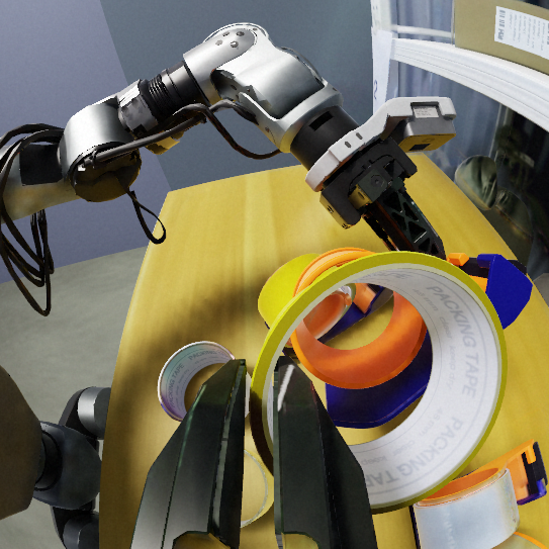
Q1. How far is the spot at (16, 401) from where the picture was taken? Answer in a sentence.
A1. The camera's distance to the spot at (16, 401) comes out to 18.7 cm.

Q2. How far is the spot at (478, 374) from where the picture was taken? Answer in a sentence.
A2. The camera's distance to the spot at (478, 374) comes out to 7.9 cm.

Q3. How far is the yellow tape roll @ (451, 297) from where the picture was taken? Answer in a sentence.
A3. The camera's distance to the yellow tape roll @ (451, 297) comes out to 8.2 cm.

